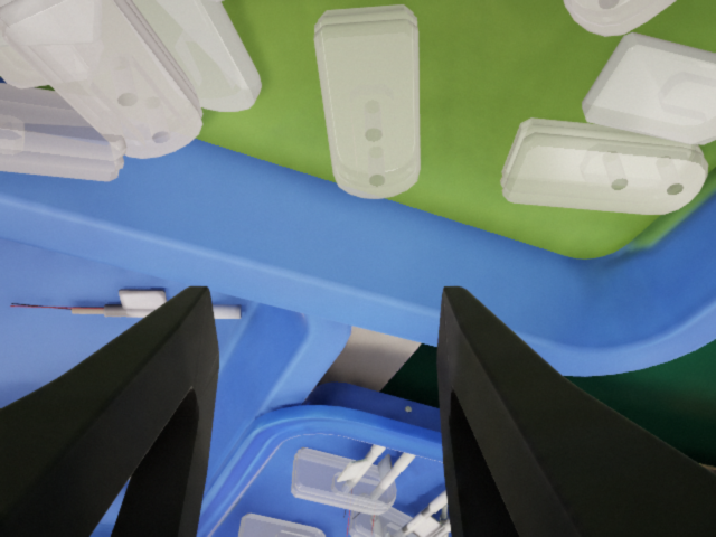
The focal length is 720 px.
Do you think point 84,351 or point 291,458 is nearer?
point 84,351

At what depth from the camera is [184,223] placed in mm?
169

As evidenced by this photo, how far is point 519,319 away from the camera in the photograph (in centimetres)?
20.0

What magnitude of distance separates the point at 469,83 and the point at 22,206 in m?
0.10

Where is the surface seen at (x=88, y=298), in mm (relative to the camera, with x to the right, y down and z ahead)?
(-95, 10, 253)

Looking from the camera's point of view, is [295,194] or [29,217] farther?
[295,194]

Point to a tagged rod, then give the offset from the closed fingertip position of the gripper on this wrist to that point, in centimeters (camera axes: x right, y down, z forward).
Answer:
(135,305), offset (-7.4, 0.6, 14.8)

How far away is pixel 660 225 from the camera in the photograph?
20.1cm

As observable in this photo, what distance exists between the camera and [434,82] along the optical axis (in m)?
0.17

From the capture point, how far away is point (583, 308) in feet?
0.69

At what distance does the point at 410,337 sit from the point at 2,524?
156 millimetres

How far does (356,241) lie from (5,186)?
83mm

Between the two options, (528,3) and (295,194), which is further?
(295,194)

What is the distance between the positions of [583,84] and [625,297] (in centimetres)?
7.1

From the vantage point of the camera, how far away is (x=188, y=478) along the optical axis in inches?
3.48

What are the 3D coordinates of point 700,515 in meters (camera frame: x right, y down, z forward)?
(0.022, 0.016, 0.046)

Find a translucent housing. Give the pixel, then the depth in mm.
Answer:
(387, 107), 158 mm

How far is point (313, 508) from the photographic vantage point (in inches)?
14.91

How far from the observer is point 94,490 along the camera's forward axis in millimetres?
60
